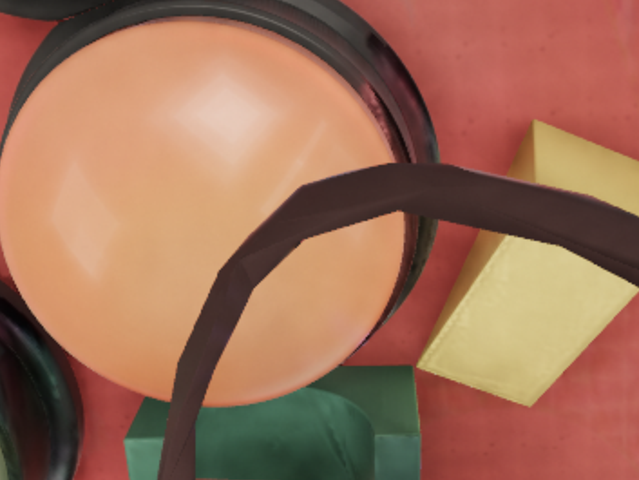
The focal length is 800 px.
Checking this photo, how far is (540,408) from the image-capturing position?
0.187 m

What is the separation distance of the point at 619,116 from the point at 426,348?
0.065 metres

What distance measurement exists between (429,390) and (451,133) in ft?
0.202

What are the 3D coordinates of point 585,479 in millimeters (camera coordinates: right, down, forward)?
(66, 59, 194)

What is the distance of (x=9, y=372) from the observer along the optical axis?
17.1cm

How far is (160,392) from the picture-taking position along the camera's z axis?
151mm

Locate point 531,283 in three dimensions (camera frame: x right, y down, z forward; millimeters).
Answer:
(43, 9, 158)

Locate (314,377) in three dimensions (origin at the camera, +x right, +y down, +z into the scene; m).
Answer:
(-0.001, 0.026, 0.149)

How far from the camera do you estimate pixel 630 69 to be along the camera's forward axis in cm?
15.9

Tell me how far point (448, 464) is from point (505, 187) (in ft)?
0.555

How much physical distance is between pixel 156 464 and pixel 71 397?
31 millimetres

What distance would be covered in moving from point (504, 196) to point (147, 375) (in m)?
0.121

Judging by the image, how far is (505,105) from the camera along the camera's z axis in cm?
16.3

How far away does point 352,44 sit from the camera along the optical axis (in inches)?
5.85

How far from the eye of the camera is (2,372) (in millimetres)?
169

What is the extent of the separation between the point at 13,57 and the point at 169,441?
129mm

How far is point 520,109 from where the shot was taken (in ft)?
0.535

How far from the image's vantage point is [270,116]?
5.07 inches
